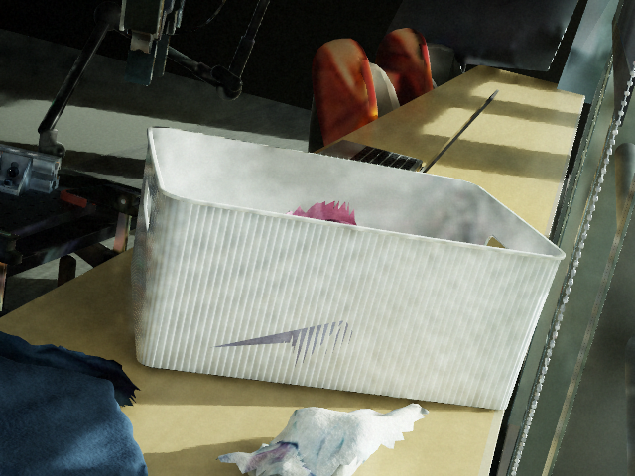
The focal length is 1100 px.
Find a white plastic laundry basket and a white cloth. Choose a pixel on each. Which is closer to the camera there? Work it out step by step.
White plastic laundry basket: at (238, 265), depth ≈ 95.0 cm
White cloth: at (352, 438), depth ≈ 81.3 cm
Compare the depths: 81.3 < 95.0
Answer: white cloth
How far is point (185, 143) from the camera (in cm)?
119.4
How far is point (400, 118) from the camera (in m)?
2.72
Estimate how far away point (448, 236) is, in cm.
128.3
